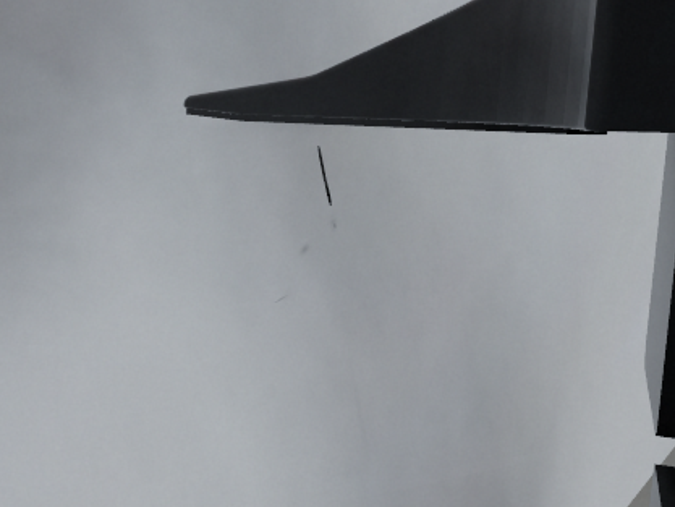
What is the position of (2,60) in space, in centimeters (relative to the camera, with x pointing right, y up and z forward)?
(-8.5, 4.9, 31.4)

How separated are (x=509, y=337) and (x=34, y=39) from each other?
277 mm

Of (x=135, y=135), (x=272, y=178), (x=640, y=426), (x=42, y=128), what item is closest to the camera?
(x=42, y=128)

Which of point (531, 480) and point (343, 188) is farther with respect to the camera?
point (531, 480)

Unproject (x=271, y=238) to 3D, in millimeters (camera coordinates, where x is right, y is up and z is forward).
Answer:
(-21, 5, 407)

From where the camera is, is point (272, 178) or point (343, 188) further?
point (343, 188)

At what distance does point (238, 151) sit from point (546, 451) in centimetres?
25.3

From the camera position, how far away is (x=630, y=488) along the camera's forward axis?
0.653 m

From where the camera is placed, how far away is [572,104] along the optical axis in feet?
0.410

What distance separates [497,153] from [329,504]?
15.7 centimetres

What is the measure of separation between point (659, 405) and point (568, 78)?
0.189ft

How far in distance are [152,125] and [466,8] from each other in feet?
0.703

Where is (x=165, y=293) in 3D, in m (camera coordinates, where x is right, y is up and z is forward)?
(-0.050, -0.012, 0.372)

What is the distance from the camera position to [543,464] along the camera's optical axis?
22.63 inches

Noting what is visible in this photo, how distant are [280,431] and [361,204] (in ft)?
0.273

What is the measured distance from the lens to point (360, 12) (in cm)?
43.0

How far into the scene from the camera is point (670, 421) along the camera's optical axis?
16.7 cm

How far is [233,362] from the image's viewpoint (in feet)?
1.311

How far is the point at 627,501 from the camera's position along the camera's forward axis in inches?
25.65

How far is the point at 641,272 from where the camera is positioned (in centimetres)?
63.4

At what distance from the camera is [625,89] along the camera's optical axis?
115 millimetres

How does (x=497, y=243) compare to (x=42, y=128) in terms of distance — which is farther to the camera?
(x=497, y=243)

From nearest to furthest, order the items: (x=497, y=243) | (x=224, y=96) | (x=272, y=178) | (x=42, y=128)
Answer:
(x=224, y=96)
(x=42, y=128)
(x=272, y=178)
(x=497, y=243)
